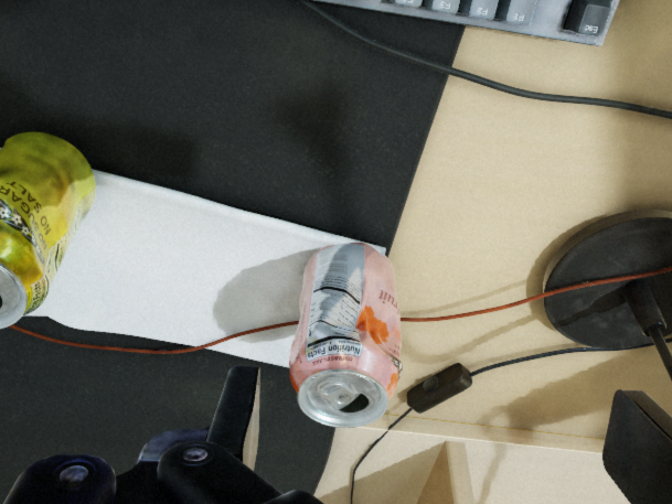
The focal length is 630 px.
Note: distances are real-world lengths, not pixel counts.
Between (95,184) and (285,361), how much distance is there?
0.206 meters

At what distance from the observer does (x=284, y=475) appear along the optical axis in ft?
1.976

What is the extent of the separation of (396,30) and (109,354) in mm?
348

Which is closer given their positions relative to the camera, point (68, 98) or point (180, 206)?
point (68, 98)

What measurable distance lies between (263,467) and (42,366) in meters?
0.215

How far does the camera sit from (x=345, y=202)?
1.424 ft

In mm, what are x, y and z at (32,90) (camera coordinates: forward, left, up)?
(389, 185, 98)

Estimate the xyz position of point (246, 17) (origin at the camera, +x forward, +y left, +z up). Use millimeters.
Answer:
(358, 50, 132)

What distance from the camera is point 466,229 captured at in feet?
1.478

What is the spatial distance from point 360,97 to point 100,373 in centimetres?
32.5

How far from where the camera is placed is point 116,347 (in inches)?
20.45

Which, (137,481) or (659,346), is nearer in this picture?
(137,481)

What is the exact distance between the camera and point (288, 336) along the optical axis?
1.674 feet

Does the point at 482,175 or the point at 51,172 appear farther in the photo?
the point at 482,175

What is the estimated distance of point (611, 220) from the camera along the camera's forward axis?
43.2 cm

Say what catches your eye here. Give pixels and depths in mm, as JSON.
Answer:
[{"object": "pink can", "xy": [336, 355], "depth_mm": 363}, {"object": "black cord switch", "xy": [452, 374], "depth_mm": 527}, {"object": "yellow can", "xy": [8, 240], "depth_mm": 325}, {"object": "black keyboard cable", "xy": [611, 104], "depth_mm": 383}]

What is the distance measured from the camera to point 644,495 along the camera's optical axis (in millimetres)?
138

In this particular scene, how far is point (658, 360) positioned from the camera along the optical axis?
52.8 cm
